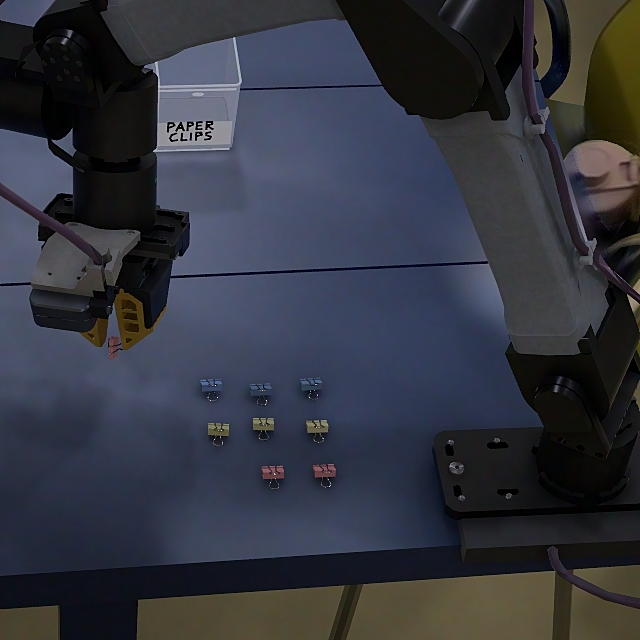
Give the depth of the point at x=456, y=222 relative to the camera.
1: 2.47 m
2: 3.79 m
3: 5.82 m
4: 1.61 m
4
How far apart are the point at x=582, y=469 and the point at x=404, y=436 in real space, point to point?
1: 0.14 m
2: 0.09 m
1
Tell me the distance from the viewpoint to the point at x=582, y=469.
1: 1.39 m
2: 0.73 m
1
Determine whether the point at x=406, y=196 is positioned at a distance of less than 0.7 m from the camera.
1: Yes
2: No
2
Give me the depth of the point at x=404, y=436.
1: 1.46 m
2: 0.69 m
1
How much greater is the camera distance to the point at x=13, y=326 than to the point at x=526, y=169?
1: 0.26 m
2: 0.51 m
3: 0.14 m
1
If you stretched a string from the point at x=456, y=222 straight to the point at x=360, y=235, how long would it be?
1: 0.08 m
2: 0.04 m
1
